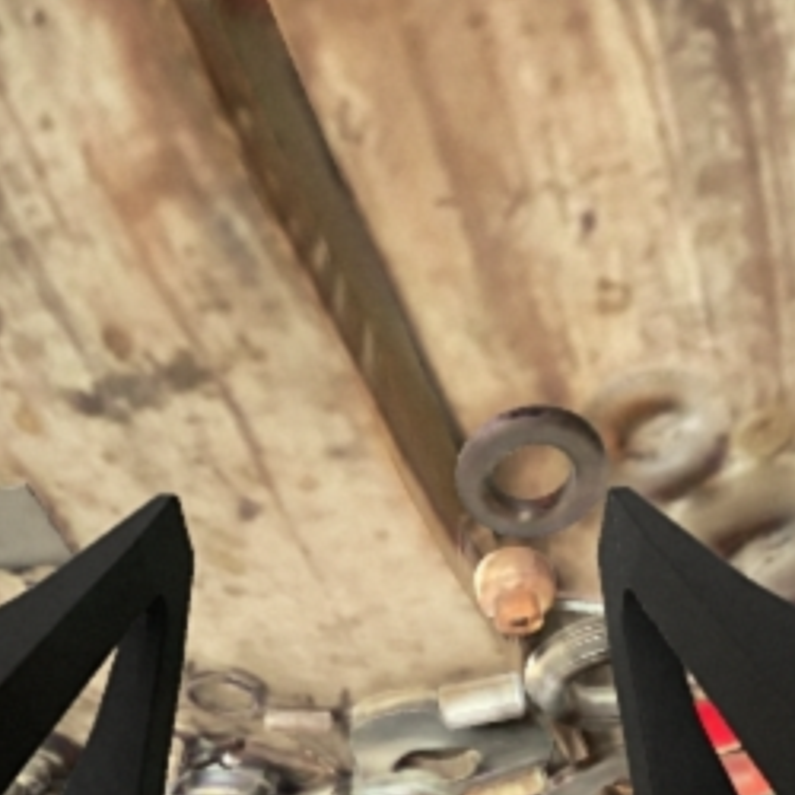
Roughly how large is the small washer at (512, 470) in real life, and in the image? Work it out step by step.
Actual span ≈ 2.9 cm
Edge pixels: (455, 470), (607, 470)
Span in the image = 607 - 455 = 152 px
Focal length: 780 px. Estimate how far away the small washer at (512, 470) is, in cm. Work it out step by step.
Depth = focal length * actual span / span in the image = 780 * 2.9 / 152 = 14.9 cm
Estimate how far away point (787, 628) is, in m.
0.06
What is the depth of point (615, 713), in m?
0.18
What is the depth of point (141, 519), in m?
0.09
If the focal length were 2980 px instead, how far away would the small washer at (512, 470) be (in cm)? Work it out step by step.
Depth = focal length * actual span / span in the image = 2980 * 2.9 / 152 = 56.9 cm
